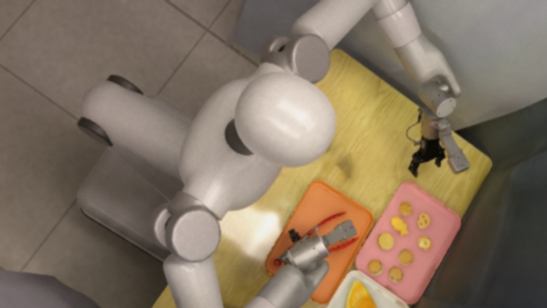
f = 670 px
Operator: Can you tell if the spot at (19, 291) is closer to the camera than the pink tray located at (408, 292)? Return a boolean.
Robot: true
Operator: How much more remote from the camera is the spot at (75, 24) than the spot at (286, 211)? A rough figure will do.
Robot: 74 cm, approximately.
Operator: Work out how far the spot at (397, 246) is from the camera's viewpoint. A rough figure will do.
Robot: Its depth is about 192 cm.
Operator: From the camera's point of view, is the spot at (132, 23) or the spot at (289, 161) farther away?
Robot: the spot at (132, 23)
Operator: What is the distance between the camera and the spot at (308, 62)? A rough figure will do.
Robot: Roughly 141 cm from the viewpoint.
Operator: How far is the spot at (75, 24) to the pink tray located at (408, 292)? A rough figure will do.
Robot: About 164 cm apart.
